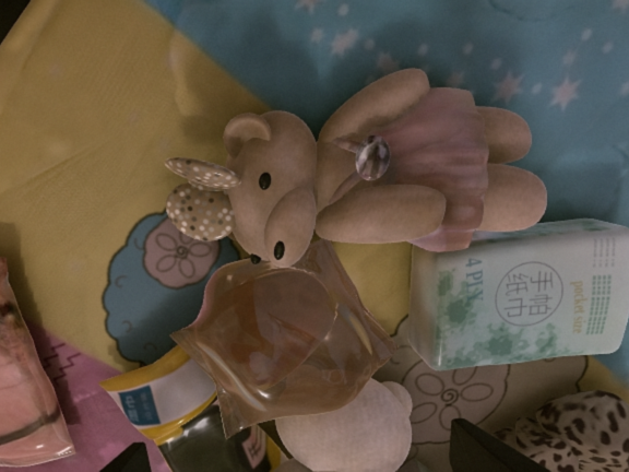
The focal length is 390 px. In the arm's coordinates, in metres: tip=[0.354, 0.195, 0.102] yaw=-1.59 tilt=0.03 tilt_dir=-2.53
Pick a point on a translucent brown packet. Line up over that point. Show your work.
Translucent brown packet: pixel (270, 355)
Where the gripper would land: (294, 400)
Gap right in the image ≈ -0.006 m
Gap up in the image ≈ 0.015 m
Image right, in the arm's axes = (cos(yaw), sin(yaw)) = (cos(-1.59), sin(-1.59)) = (-0.019, -1.000)
Image up, in the arm's axes = (-sin(yaw), cos(yaw)) = (1.000, -0.019)
Move = gap right · image right + gap up · image up = -0.006 · (-0.019, -1.000) + 0.015 · (1.000, -0.019) = (0.015, 0.006) m
Target = tip + move = (0.354, 0.195) + (0.015, 0.006) = (0.369, 0.201) m
Length of the move = √(0.015² + 0.006²) = 0.016 m
Already lined up (within 0.02 m)? 0.016 < 0.02, so yes
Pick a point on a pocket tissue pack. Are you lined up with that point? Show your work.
Pocket tissue pack: pixel (473, 288)
Where the gripper would land: (294, 400)
Gap right in the image ≈ 0.070 m
Gap up in the image ≈ 0.015 m
Image right, in the arm's axes = (cos(yaw), sin(yaw)) = (cos(-1.59), sin(-1.59)) = (-0.019, -1.000)
Image up, in the arm's axes = (-sin(yaw), cos(yaw)) = (1.000, -0.019)
Move = gap right · image right + gap up · image up = 0.070 · (-0.019, -1.000) + 0.015 · (1.000, -0.019) = (0.014, -0.070) m
Target = tip + move = (0.354, 0.195) + (0.014, -0.070) = (0.368, 0.125) m
Length of the move = √(0.014² + (-0.070)²) = 0.071 m
Lined up (within 0.02 m)? 0.071 ≥ 0.02, so no
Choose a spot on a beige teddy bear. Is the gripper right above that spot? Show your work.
Beige teddy bear: pixel (382, 178)
Where the gripper would land: (294, 400)
Gap right in the image ≈ 0.035 m
Gap up in the image ≈ 0.060 m
Image right, in the arm's axes = (cos(yaw), sin(yaw)) = (cos(-1.59), sin(-1.59)) = (-0.019, -1.000)
Image up, in the arm's axes = (-sin(yaw), cos(yaw)) = (1.000, -0.019)
Move = gap right · image right + gap up · image up = 0.035 · (-0.019, -1.000) + 0.060 · (1.000, -0.019) = (0.059, -0.036) m
Target = tip + move = (0.354, 0.195) + (0.059, -0.036) = (0.413, 0.159) m
Length of the move = √(0.059² + (-0.036)²) = 0.069 m
Lined up (within 0.02 m)? 0.069 ≥ 0.02, so no
